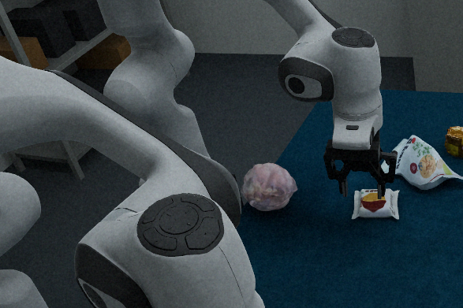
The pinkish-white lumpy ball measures 11 centimeters across.
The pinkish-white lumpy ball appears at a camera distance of 130 centimeters.
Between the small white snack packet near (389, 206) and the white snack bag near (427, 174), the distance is 11 centimeters.
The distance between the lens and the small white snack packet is 126 centimeters.
